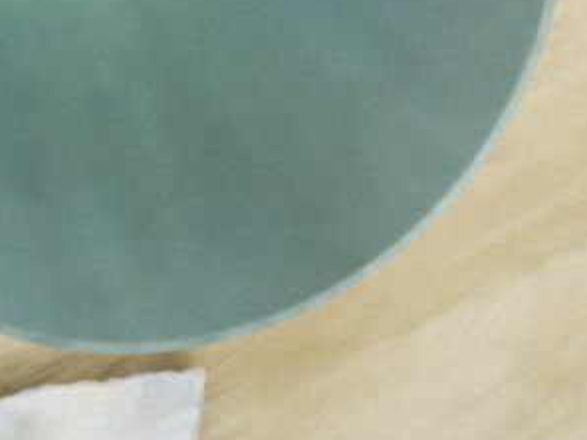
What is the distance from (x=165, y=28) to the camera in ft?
0.80

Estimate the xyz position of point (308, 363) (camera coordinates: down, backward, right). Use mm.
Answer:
(32, -357, 3)

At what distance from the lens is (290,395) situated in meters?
0.36

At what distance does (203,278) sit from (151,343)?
0.01 meters

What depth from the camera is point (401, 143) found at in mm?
199

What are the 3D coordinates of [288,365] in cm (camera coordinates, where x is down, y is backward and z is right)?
(3.3, -35.5, -0.1)

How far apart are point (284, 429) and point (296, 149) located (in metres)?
0.16

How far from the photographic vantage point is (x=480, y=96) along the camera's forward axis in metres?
0.19

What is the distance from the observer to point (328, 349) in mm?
357

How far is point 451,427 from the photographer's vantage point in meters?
0.38

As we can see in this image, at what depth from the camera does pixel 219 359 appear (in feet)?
1.14

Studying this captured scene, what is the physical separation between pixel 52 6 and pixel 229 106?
0.05m

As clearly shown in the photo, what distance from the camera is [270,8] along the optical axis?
0.23m

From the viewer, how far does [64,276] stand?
192mm

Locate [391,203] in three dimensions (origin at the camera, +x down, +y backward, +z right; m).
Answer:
(-0.002, -0.194, 0.012)
